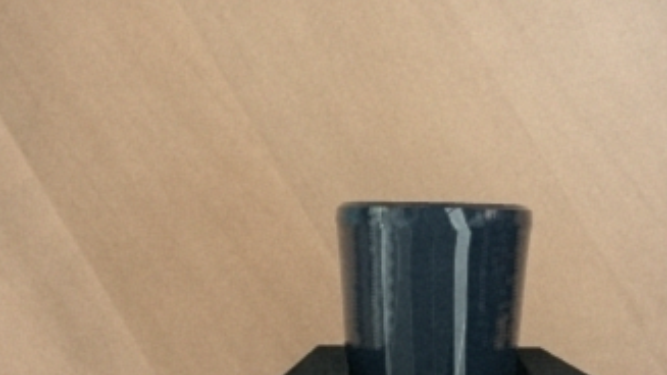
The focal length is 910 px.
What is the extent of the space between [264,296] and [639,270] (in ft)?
0.26

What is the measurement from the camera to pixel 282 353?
195 mm

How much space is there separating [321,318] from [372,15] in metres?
0.07

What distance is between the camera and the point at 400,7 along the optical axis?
191 mm

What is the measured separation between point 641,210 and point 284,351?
80 mm

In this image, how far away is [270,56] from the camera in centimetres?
19.3

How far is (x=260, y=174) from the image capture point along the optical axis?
0.19m

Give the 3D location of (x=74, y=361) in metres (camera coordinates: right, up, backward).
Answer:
(-0.057, -0.038, -0.199)

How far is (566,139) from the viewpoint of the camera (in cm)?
18.9

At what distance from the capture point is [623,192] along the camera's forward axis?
0.19 m

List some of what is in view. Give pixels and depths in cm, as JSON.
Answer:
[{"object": "dark blue shaker", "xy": [429, 359], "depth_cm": 9.4}]

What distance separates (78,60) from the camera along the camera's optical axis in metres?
0.20

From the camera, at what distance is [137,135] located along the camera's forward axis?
19.6cm

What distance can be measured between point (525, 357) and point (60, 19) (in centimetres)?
13.6

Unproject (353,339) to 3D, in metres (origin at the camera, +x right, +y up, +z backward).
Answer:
(0.002, -0.017, -0.099)
